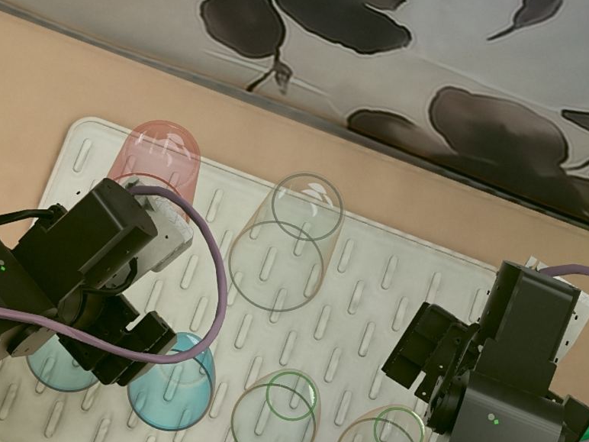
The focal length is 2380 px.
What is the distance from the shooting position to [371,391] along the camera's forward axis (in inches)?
80.45

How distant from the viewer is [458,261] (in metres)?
2.107

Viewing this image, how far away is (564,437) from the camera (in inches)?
60.13

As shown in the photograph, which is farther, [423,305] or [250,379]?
[250,379]

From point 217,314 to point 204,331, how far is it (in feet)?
1.229

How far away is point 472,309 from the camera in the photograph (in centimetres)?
209.0

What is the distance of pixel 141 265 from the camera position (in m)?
1.788

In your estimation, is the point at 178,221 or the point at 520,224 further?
the point at 520,224

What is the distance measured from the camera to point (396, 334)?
207.0 cm

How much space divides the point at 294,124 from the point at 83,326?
41.5cm

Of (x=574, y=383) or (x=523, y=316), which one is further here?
(x=574, y=383)

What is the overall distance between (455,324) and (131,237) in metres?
0.239

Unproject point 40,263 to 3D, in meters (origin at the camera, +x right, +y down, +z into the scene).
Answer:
(-0.180, 0.030, 1.683)

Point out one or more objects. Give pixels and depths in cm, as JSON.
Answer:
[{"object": "clear cup", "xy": [275, 237], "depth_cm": 194.2}]

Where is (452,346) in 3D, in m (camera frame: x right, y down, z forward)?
(0.113, 0.090, 1.696)

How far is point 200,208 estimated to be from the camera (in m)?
2.079

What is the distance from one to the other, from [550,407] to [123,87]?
0.705 m

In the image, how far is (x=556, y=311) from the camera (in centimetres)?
156.5
